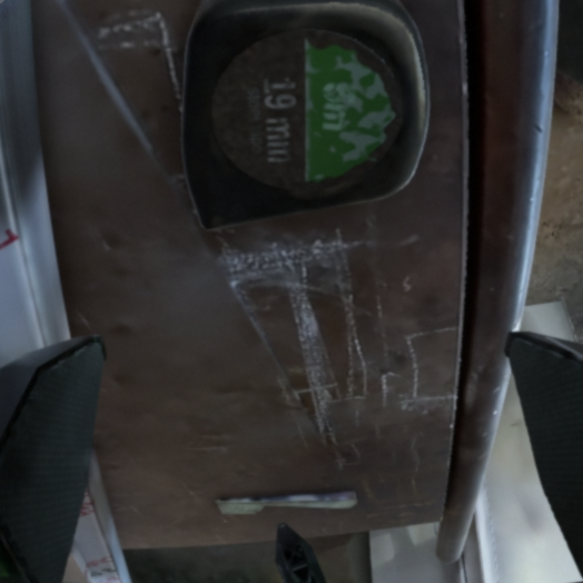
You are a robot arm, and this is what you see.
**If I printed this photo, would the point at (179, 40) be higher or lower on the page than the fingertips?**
higher

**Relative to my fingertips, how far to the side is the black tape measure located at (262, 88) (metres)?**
left 0.010 m

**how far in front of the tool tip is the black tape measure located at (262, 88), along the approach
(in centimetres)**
5.9 cm

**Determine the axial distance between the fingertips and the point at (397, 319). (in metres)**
0.145 m

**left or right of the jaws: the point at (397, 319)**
right

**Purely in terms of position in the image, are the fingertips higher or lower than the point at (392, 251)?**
lower

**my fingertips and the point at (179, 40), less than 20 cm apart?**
yes

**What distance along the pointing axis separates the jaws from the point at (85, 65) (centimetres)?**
9.8 cm

